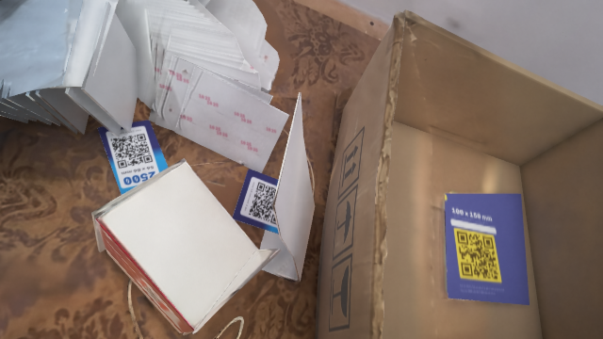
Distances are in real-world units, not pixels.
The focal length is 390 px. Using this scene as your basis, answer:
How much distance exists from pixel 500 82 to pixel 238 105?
0.333 m

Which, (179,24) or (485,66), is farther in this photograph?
(485,66)

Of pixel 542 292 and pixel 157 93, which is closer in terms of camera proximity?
pixel 157 93

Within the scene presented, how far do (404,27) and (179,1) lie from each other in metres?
0.245

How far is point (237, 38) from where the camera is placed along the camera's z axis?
486mm

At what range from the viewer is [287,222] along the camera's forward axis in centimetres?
34.3

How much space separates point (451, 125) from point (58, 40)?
19.88 inches

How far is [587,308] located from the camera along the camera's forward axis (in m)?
0.498

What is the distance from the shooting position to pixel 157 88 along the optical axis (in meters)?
0.433

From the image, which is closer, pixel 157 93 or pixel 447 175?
pixel 157 93

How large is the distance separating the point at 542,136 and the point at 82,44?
0.611 meters

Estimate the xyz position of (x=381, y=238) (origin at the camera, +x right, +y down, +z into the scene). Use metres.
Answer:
(0.062, 0.054, 0.306)

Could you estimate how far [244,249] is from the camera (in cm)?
32.9

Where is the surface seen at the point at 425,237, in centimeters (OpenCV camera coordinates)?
(16.9, 9.3, 53.2)

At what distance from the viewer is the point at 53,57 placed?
0.305 m

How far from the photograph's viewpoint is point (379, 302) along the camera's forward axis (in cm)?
28.5

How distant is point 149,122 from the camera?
452mm

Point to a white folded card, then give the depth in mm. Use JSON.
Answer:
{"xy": [292, 194], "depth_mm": 351}
